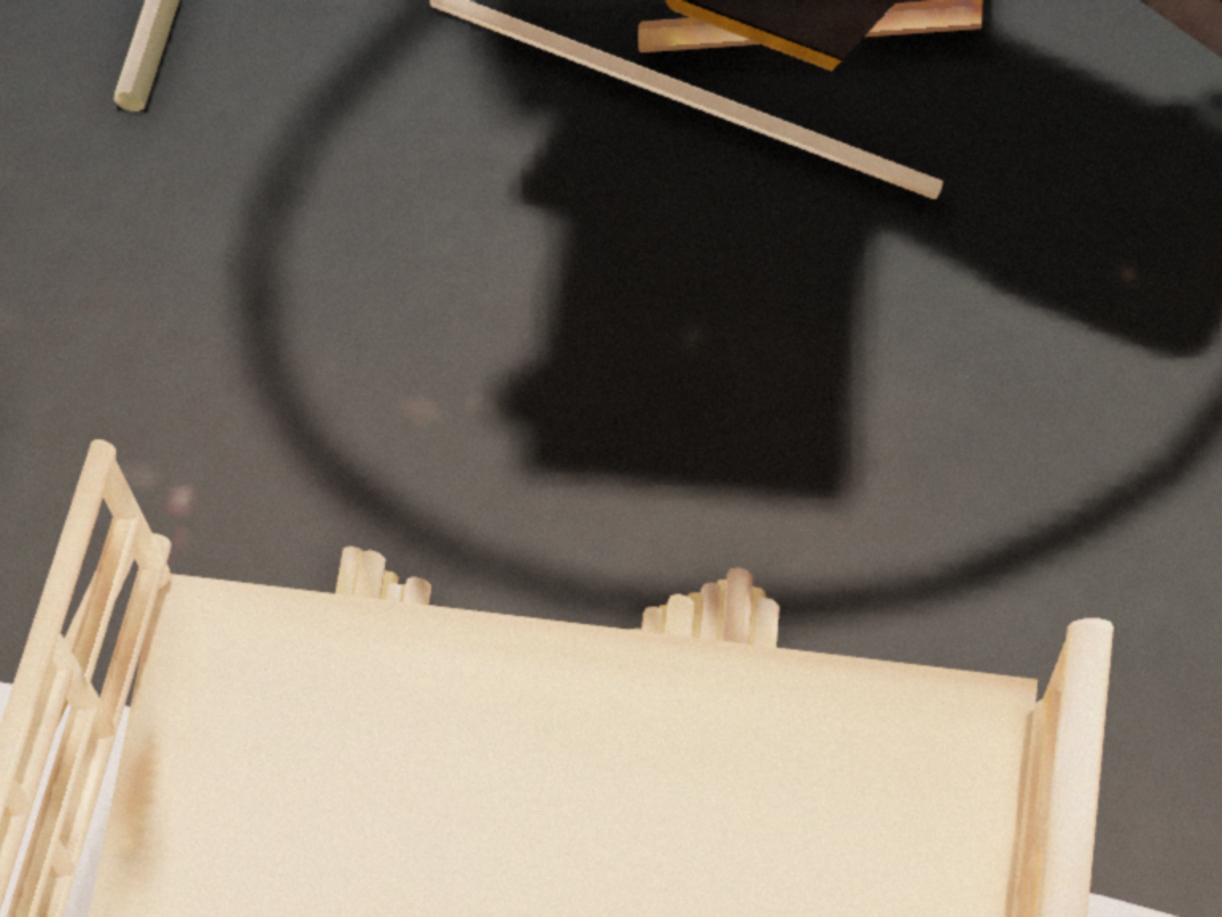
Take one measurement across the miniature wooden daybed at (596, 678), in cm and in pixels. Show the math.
Physical size ≈ 15.2 cm
Opposite edges: (14, 678), (1108, 678)
Size in the image = 1108 - 14 = 1094 px
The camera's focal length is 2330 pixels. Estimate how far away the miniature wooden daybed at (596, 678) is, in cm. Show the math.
Depth = focal length × physical size / size in the image = 2330 × 15.2 / 1094 = 32.4 cm
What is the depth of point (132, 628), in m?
0.36
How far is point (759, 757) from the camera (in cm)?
35.3
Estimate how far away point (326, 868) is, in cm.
34.8
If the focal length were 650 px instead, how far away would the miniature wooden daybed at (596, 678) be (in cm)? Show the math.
Depth = focal length × physical size / size in the image = 650 × 15.2 / 1094 = 9.0 cm
